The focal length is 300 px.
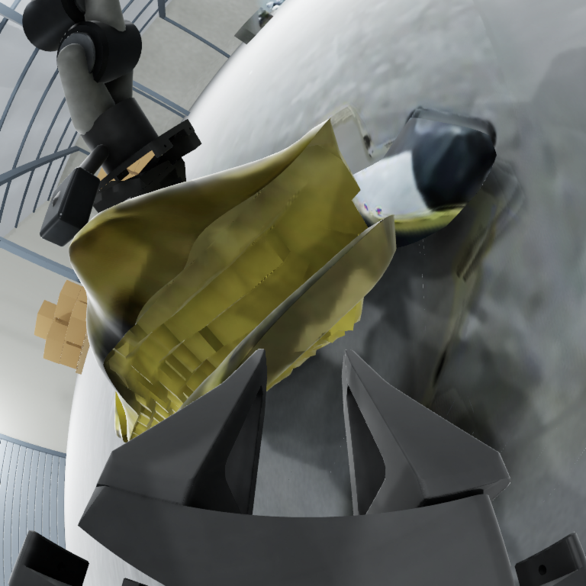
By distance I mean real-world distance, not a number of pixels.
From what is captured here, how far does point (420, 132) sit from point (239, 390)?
0.297m

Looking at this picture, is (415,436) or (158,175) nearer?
(415,436)

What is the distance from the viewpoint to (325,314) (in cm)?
14.9

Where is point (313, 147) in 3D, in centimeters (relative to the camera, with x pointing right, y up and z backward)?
(1.0, 7.1, -13.4)

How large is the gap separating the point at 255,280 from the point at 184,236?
52 millimetres

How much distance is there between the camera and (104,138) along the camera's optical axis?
17.8 cm

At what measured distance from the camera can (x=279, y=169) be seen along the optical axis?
0.128 metres

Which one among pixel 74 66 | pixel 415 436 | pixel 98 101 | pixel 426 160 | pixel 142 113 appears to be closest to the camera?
pixel 415 436

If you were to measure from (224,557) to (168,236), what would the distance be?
138mm

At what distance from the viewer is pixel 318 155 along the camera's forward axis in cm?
13.5

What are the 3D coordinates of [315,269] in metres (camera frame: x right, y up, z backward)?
(0.014, 0.014, -0.184)

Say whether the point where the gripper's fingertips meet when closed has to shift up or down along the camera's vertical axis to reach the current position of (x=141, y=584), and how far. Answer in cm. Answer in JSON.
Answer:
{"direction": "down", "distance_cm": 5.5}

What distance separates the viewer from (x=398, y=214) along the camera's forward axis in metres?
0.236

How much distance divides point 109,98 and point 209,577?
27.4 centimetres

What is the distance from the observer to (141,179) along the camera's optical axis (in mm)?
199

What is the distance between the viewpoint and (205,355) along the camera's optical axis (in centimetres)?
22.2

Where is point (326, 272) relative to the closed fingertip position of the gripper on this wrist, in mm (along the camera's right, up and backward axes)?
(11, 37, -24)

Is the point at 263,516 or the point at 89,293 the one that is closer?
the point at 263,516

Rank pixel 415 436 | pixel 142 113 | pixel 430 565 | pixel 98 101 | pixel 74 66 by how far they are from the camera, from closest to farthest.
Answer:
pixel 430 565
pixel 415 436
pixel 74 66
pixel 98 101
pixel 142 113

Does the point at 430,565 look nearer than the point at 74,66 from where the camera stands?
Yes

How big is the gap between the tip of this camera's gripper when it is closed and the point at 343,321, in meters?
0.092

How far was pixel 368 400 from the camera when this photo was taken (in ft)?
0.240

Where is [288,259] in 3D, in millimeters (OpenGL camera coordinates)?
(-3, 20, -177)

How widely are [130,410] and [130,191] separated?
201mm

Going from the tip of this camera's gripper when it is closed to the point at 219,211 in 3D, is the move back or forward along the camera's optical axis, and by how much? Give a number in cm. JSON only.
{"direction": "forward", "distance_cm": 1.8}

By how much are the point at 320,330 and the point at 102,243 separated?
13.1 cm

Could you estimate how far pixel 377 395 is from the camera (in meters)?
0.072
